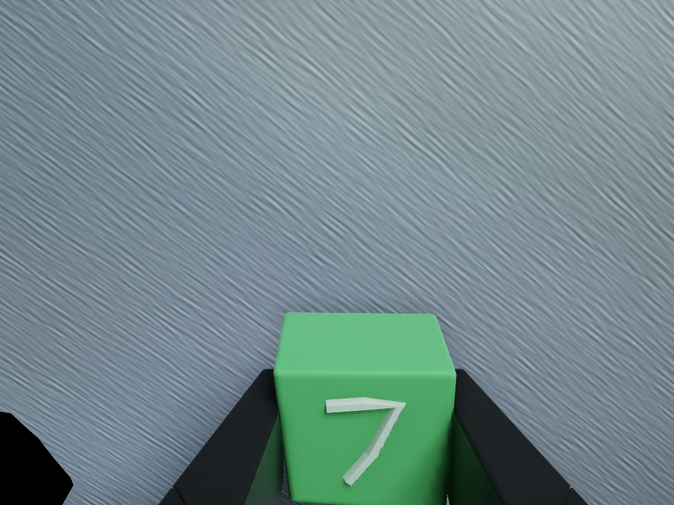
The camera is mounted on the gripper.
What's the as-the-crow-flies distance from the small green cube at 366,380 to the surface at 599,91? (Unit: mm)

82 mm

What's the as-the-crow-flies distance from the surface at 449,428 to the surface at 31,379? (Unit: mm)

109 mm

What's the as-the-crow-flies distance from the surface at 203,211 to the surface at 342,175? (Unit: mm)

33 mm

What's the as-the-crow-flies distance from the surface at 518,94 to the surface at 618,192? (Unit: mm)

33 mm

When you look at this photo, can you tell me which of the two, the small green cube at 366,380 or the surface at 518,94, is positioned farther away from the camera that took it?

the surface at 518,94

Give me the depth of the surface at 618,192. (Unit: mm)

148 mm

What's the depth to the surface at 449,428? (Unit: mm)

110 mm

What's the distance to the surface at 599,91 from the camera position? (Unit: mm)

141 mm

